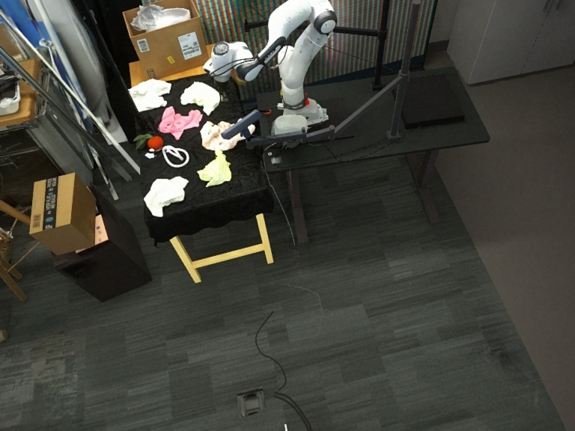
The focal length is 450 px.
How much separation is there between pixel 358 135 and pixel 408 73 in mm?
484

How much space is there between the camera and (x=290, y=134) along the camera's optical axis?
1851mm

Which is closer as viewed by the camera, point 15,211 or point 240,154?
point 240,154

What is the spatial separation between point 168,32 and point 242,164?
88.9 centimetres

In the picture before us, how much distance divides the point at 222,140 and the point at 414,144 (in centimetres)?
101.0

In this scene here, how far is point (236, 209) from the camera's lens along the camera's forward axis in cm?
227.0

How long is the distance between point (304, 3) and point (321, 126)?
2.442ft

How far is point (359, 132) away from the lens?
2.466m

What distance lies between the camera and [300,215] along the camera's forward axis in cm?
310.0

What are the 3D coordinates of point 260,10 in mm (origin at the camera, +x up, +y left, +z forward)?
(1381, 179, 3027)

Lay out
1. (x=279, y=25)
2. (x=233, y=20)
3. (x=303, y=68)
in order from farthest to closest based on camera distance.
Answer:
(x=233, y=20), (x=303, y=68), (x=279, y=25)

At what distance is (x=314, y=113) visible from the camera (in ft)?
7.931

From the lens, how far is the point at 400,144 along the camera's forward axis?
2397 mm

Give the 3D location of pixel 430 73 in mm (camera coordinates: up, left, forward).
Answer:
(844, -849, 2681)

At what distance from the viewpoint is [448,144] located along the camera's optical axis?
237.5cm

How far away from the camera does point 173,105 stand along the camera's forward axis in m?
2.570

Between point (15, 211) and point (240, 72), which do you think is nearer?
point (240, 72)
